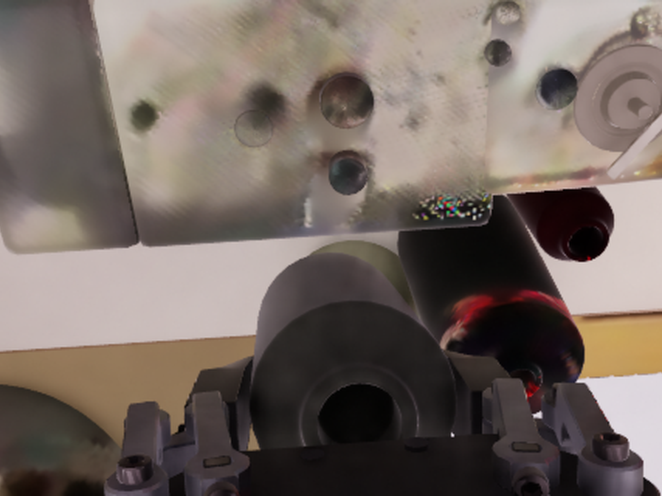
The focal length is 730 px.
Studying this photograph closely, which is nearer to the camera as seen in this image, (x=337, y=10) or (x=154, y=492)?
(x=154, y=492)

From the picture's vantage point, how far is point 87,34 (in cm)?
30.2

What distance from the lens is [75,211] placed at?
1.110 feet

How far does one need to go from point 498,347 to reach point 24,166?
286 mm

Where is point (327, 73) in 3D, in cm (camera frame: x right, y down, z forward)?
(-0.1, -7.5, 31.5)

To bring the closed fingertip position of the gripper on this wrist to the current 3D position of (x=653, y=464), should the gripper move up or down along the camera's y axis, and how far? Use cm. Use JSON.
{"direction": "down", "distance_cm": 18.2}

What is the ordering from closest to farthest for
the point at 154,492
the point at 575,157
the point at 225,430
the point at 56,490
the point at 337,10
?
the point at 154,492 < the point at 225,430 < the point at 337,10 < the point at 575,157 < the point at 56,490

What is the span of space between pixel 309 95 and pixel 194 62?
0.167ft

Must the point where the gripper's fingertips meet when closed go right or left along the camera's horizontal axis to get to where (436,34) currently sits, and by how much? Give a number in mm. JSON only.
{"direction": "right", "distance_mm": 41}

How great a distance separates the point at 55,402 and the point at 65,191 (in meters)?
0.398

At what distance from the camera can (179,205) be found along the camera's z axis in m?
0.341

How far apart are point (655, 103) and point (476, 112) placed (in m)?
0.077

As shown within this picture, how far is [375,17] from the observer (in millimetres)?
305

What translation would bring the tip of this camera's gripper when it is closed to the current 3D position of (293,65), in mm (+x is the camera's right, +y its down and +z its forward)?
(-20, -114, 78)

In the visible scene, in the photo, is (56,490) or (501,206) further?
(56,490)

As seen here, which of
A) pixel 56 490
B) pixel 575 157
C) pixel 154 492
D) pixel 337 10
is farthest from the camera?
pixel 56 490

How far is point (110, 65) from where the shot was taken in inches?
12.22

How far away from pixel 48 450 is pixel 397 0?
522 mm

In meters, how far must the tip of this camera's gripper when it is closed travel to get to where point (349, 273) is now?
0.028

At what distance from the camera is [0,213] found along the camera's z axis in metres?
0.338

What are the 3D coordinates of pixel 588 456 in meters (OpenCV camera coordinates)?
(0.042, 0.034, 0.119)

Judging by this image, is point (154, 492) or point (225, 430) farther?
point (225, 430)

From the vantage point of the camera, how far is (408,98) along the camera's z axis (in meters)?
0.321

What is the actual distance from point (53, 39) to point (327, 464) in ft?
0.784

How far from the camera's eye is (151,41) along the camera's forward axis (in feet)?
1.002

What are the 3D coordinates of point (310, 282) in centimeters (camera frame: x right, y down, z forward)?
(-0.6, 1.1, 23.0)

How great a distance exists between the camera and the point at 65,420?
663mm
